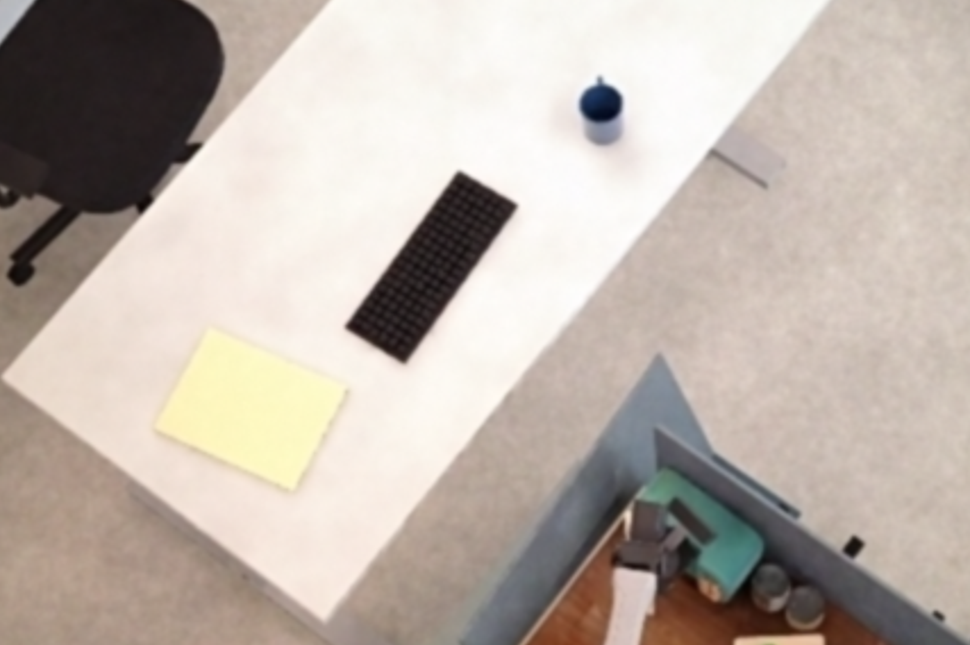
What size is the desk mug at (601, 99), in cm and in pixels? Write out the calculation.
True span ≈ 12.4 cm
Opposite edges: (601, 75), (601, 144)
Span in the image = 144 - 75 = 69 px
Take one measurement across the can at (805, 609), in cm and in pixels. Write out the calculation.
True span ≈ 7.5 cm
Opposite edges: (805, 585), (805, 630)
Span in the image = 630 - 585 = 45 px
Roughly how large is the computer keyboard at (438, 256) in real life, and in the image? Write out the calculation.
True span ≈ 35.5 cm
Opposite edges: (375, 345), (488, 187)
Span in the image = sqrt((488 - 375)^2 + (345 - 187)^2) = 194 px
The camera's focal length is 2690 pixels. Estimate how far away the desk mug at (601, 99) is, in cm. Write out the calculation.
Depth = focal length * true span / span in the image = 2690 * 12.4 / 69 = 483.4 cm
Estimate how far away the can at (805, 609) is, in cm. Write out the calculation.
Depth = focal length * true span / span in the image = 2690 * 7.5 / 45 = 448.3 cm
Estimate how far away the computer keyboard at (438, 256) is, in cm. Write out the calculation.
Depth = focal length * true span / span in the image = 2690 * 35.5 / 194 = 492.2 cm
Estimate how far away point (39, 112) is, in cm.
525.9
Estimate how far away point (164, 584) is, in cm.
536.8
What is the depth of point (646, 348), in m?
5.482
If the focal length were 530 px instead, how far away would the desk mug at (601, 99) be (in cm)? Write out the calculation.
Depth = focal length * true span / span in the image = 530 * 12.4 / 69 = 95.2 cm
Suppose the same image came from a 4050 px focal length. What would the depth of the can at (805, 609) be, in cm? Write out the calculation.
Depth = focal length * true span / span in the image = 4050 * 7.5 / 45 = 675.0 cm
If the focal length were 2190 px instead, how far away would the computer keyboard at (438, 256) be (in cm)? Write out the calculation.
Depth = focal length * true span / span in the image = 2190 * 35.5 / 194 = 400.7 cm
